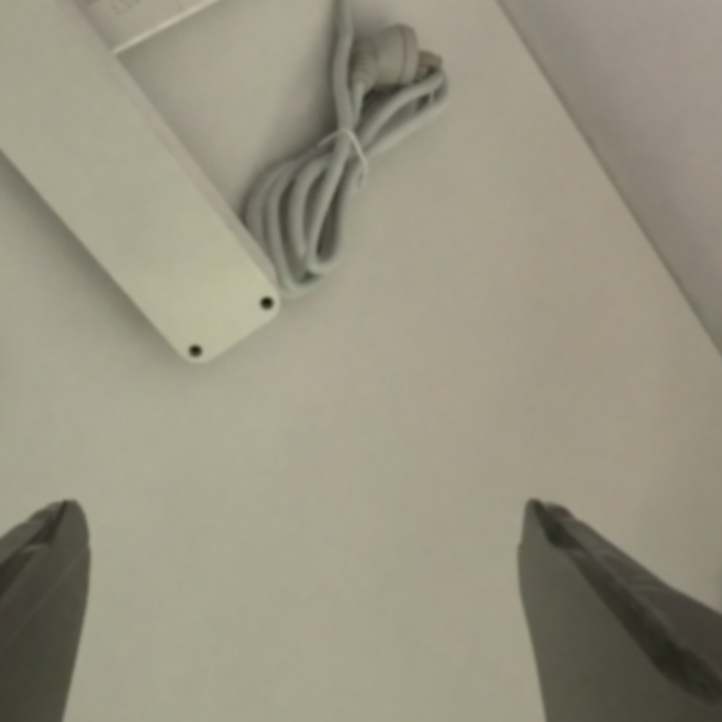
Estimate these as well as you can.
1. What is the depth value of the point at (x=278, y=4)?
46.0 cm.
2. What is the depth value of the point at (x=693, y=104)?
66.2 cm.
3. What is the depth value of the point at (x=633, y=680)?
9.2 cm.
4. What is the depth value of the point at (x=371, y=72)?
46.9 cm.
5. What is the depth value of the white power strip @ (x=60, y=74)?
31.3 cm.
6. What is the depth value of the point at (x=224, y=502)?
40.4 cm.
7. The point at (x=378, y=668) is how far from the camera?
46.6 cm.
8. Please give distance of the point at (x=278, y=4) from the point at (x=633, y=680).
43.0 cm.
